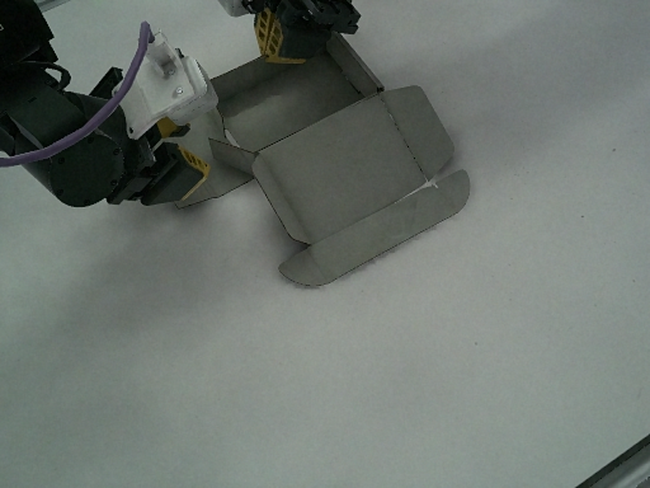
<question>Between pixel (226, 455) and pixel (238, 136), which is at greater depth?</question>
<answer>pixel (238, 136)</answer>
<question>Next: pixel (389, 41) or pixel (254, 289), which is closer to the camera?</question>
<answer>pixel (254, 289)</answer>
<question>What's the camera's distance to pixel (123, 407) in cm? Just the number.</question>
<answer>70.6</answer>
